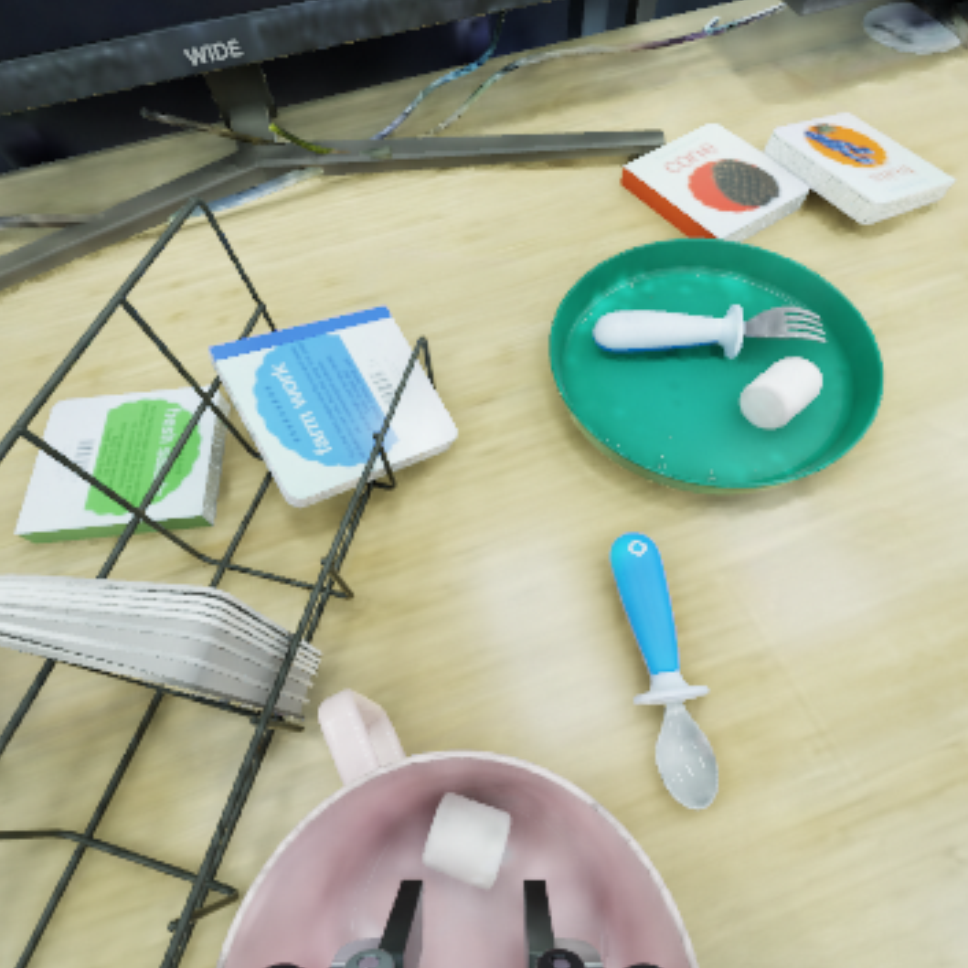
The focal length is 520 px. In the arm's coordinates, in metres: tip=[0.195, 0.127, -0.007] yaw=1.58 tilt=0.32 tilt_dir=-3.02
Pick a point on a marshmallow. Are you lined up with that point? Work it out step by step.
Marshmallow: at (462, 832)
Going straight down, the gripper lands at: (480, 887)
Error right in the picture: about -0.006 m
Error up in the picture: about 0.022 m
Picture right, in the arm's axes = (cos(yaw), sin(yaw)) = (cos(1.58), sin(1.58)) = (-0.009, 1.000)
Picture up, in the arm's axes = (-sin(yaw), cos(yaw)) = (-1.000, -0.009)
Move = error right * picture right + error up * picture up = -0.006 * (-0.009, 1.000) + 0.022 * (-1.000, -0.009) = (-0.022, -0.006) m
New position = tip + move = (0.195, 0.127) + (-0.022, -0.006) = (0.173, 0.121) m
Distance to move = sqrt((-0.022)^2 + (-0.006)^2) = 0.023 m
Lined up (within 0.02 m)? 0.023 >= 0.02, so no
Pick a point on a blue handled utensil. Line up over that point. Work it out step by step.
Blue handled utensil: at (673, 755)
Going straight down, the gripper lands at: (480, 887)
Error right in the picture: about 0.084 m
Error up in the picture: about 0.050 m
Picture right, in the arm's axes = (cos(yaw), sin(yaw)) = (cos(1.58), sin(1.58)) = (-0.009, 1.000)
Picture up, in the arm's axes = (-sin(yaw), cos(yaw)) = (-1.000, -0.009)
Move = error right * picture right + error up * picture up = 0.084 * (-0.009, 1.000) + 0.050 * (-1.000, -0.009) = (-0.051, 0.084) m
New position = tip + move = (0.195, 0.127) + (-0.051, 0.084) = (0.144, 0.211) m
Distance to move = sqrt((-0.051)^2 + 0.084^2) = 0.098 m
Lined up before moving (within 0.02 m)? 0.098 >= 0.02, so no
